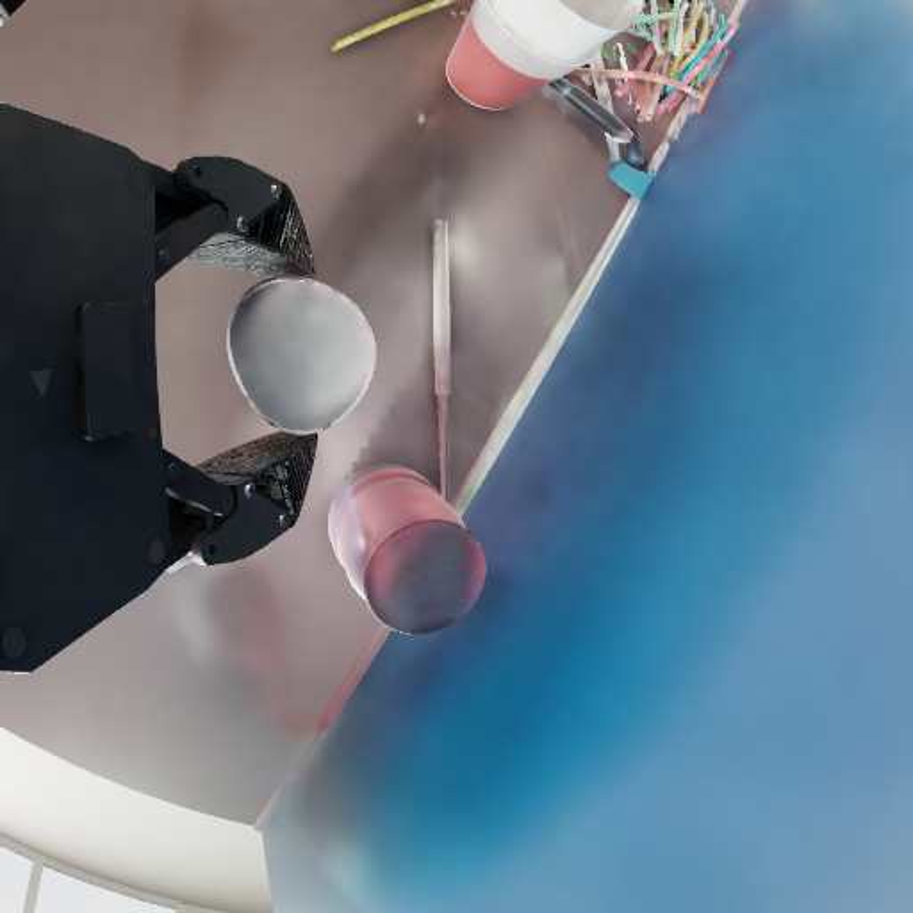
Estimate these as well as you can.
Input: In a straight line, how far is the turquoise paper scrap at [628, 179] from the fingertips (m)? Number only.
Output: 0.280
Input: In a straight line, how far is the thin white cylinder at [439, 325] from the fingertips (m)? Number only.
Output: 0.099
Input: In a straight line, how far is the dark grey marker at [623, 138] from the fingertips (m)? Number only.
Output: 0.282
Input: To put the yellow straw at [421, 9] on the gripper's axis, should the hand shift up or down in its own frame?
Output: up
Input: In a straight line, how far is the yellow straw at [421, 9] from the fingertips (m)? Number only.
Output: 0.254
